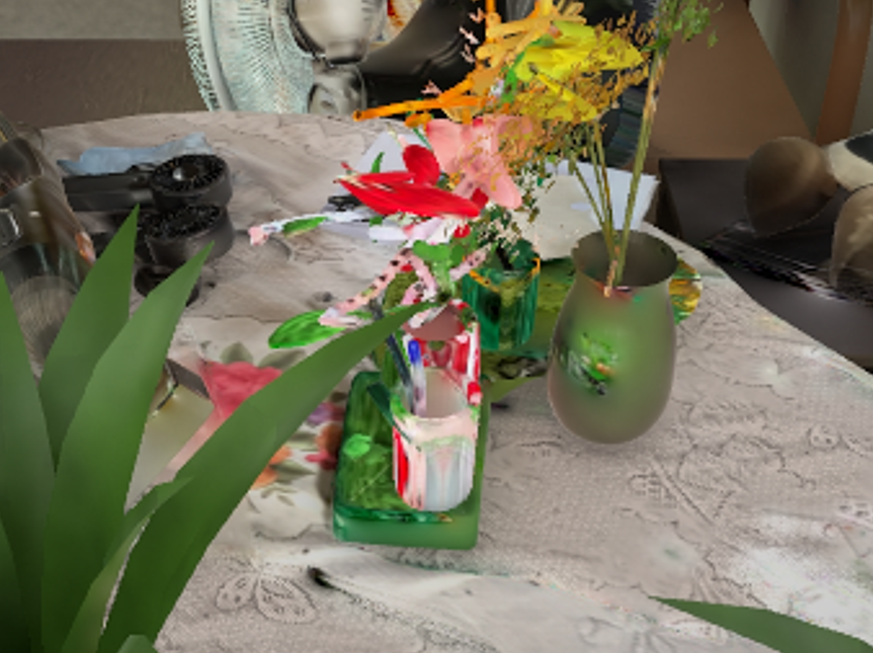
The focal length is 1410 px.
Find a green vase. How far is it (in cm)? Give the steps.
Pixel: (616, 331)
Edges: (553, 336), (676, 339)
Span in the image = sqrt((676 - 553)^2 + (339 - 336)^2) = 123 px
Actual span: about 9.4 cm
Depth = focal length * actual span / span in the image = 1410 * 9.4 / 123 = 107.8 cm
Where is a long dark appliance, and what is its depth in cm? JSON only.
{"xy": [34, 200], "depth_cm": 123.7}
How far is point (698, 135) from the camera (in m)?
2.493
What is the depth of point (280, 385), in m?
0.466
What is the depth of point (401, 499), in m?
1.033
